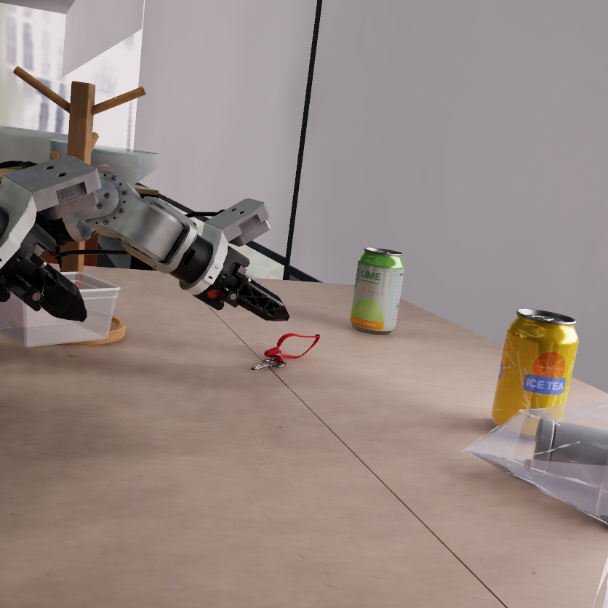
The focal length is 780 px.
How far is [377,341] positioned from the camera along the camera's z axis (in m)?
1.04

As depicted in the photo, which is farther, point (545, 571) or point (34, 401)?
point (34, 401)

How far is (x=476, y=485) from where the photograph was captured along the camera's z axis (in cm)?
59.4

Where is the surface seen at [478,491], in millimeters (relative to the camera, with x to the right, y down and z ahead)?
(133, 143, 584)

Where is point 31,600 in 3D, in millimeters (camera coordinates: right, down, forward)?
(-134, 146, 383)

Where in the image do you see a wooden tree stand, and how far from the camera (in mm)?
(84, 148), 849 mm

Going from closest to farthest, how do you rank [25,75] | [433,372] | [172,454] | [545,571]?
[545,571], [172,454], [25,75], [433,372]

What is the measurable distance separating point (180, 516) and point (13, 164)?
0.33 meters

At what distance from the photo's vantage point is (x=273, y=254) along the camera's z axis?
269.7 centimetres

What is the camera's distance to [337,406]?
746 millimetres

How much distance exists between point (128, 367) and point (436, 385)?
1.102 ft

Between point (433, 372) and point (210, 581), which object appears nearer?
point (210, 581)

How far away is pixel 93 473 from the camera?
534 millimetres

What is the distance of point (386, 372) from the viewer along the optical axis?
35.08 inches

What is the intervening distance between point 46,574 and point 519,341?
1.503 feet

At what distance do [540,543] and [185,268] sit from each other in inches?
16.65

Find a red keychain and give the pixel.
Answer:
(276, 350)

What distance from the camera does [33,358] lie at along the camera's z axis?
2.537ft

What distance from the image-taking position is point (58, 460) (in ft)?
1.80
